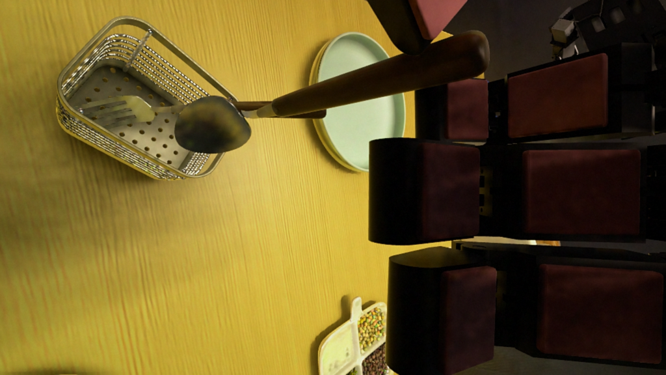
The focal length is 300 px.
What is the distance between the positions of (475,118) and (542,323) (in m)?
0.074

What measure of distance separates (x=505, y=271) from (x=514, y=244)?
16 mm

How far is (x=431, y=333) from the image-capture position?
68mm

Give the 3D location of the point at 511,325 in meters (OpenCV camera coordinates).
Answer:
(0.052, 0.040, 0.087)

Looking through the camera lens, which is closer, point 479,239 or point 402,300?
point 402,300

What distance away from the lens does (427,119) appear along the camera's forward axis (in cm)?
11.8

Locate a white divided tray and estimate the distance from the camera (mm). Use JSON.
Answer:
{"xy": [358, 312], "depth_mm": 456}

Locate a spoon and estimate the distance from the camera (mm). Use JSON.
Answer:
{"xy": [391, 75], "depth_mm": 112}

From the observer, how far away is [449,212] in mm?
74

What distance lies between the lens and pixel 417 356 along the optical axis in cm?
6.8

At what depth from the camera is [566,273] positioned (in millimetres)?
79

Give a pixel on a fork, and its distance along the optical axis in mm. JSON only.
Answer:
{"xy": [136, 106], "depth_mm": 243}

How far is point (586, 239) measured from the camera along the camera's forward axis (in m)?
0.084

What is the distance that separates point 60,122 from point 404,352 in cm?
27.8

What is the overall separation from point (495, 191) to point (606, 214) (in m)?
0.027

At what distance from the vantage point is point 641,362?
0.077 metres

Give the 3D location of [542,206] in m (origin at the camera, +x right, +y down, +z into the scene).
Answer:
(0.059, 0.005, 0.083)

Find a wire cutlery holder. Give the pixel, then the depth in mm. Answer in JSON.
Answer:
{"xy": [76, 80], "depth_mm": 210}

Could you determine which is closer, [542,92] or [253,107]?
[542,92]

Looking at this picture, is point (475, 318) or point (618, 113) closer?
point (475, 318)

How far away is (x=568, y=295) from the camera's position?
0.079 metres
